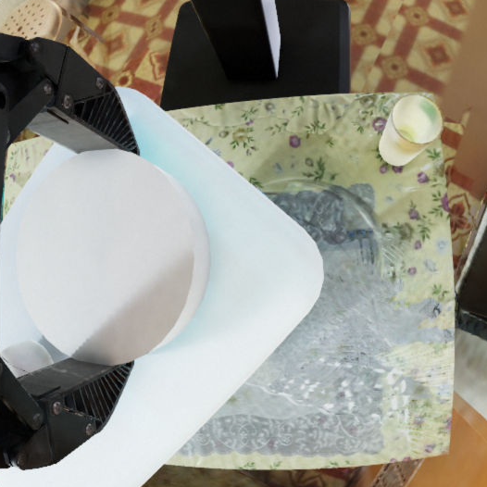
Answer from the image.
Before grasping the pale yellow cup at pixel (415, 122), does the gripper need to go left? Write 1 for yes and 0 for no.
0
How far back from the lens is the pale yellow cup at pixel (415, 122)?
0.493 metres
